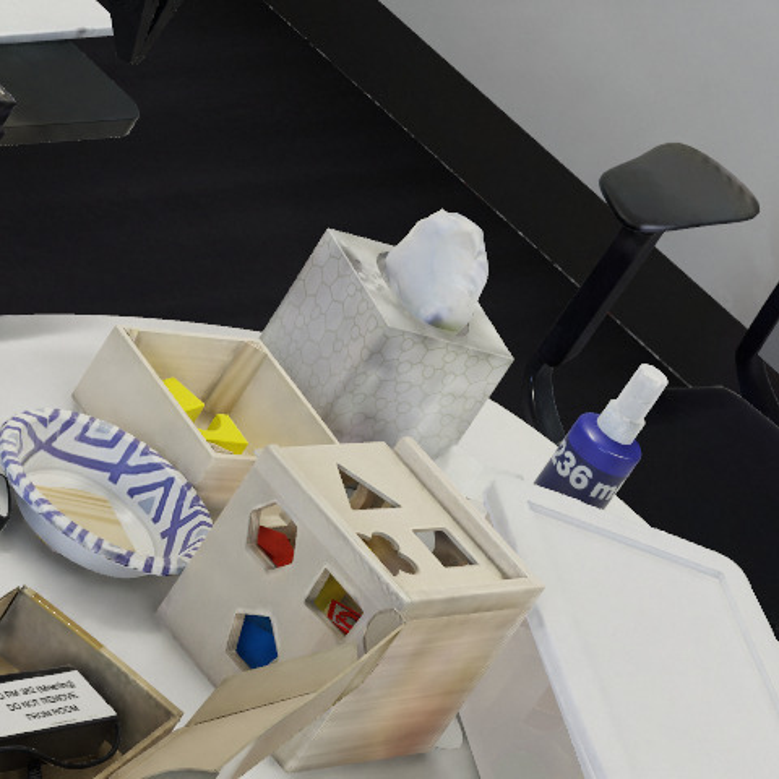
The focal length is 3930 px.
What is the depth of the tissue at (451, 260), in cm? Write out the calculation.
Physical size ≈ 7.5 cm
Edge pixels: (406, 306), (481, 231)
Size in the image = √((481 − 406)² + (306 − 231)²) = 106 px
Distance from the camera = focal length × physical size / size in the image = 3930 × 7.5 / 106 = 278.1 cm
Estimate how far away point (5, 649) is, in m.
2.27
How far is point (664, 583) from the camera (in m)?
2.55
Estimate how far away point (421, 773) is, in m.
2.43
